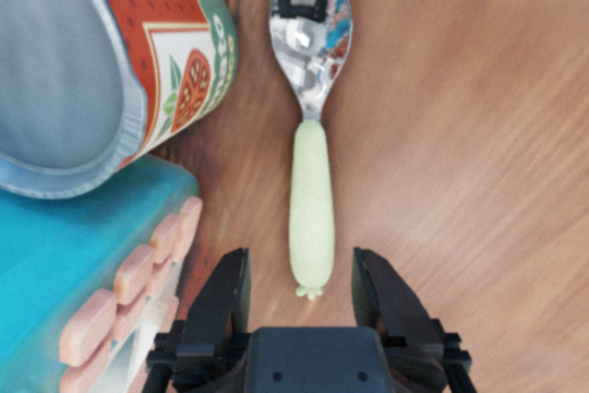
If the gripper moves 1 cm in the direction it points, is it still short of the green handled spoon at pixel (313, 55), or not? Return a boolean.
true
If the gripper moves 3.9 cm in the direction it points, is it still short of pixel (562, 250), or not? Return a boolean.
false
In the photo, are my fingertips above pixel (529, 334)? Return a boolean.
true
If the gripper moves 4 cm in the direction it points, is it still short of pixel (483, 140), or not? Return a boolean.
false
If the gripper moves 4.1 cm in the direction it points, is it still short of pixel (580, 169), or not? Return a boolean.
false
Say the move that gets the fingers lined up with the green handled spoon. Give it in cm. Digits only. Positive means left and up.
[-0.5, 8.4]
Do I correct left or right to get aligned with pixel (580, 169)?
right
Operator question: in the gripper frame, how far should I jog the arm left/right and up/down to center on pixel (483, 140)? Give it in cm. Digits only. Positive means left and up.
[-7.9, 5.0]
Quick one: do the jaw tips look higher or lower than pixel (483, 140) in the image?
lower
